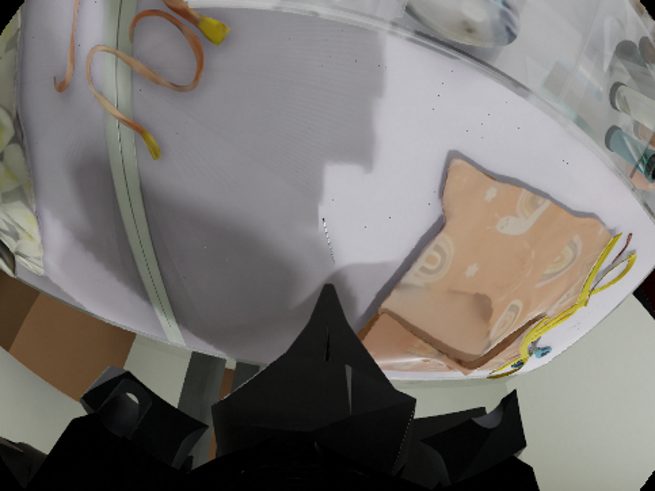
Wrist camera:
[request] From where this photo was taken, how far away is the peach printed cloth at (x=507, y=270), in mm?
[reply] 163 mm
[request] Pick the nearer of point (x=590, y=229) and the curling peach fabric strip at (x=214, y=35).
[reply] The curling peach fabric strip at (x=214, y=35)
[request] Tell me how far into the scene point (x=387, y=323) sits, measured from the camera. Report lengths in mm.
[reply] 196 mm
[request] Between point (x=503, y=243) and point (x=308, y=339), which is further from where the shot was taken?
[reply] Point (x=503, y=243)
